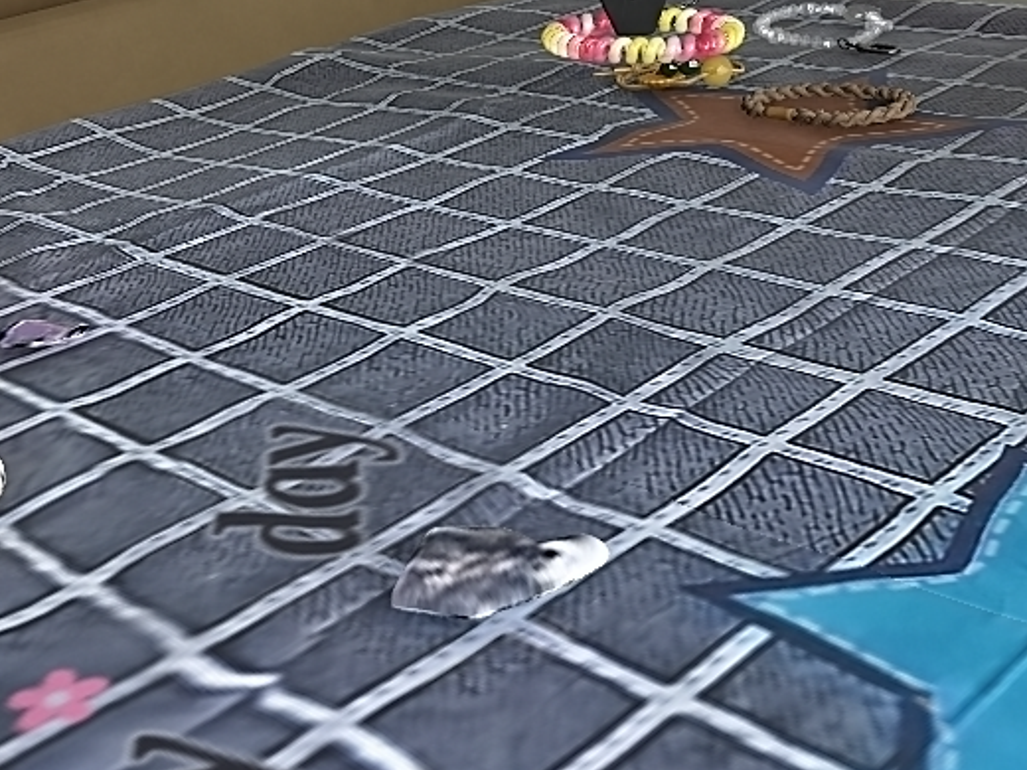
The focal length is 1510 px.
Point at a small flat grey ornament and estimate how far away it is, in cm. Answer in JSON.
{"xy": [478, 577], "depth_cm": 29.2}
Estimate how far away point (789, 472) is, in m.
0.328
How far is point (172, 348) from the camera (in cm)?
43.0
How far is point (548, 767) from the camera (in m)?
0.248
